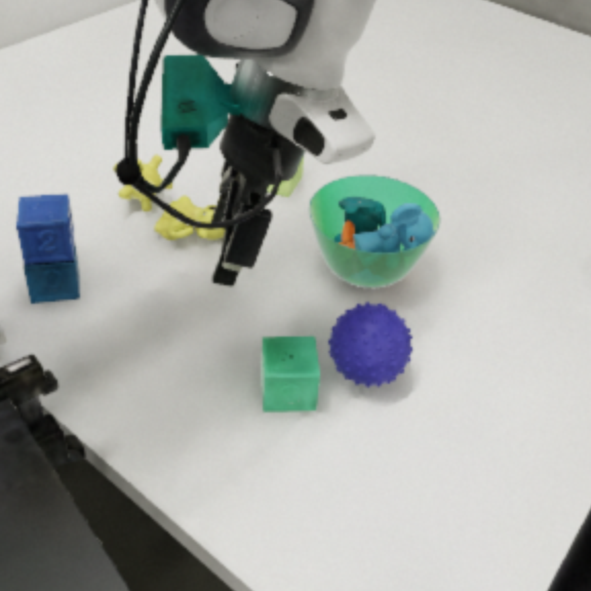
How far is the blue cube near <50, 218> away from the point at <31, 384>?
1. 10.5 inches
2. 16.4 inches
1
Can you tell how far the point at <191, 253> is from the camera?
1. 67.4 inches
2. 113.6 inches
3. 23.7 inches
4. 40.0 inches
4
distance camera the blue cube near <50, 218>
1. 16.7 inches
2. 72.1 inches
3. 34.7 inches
3
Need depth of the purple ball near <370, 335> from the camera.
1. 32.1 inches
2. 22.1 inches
1
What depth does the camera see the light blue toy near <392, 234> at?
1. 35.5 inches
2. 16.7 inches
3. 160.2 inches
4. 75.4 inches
1
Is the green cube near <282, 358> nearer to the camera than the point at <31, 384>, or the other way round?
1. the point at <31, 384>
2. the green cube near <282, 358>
1
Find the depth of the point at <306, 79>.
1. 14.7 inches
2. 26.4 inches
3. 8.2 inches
2
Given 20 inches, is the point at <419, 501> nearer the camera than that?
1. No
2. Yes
1
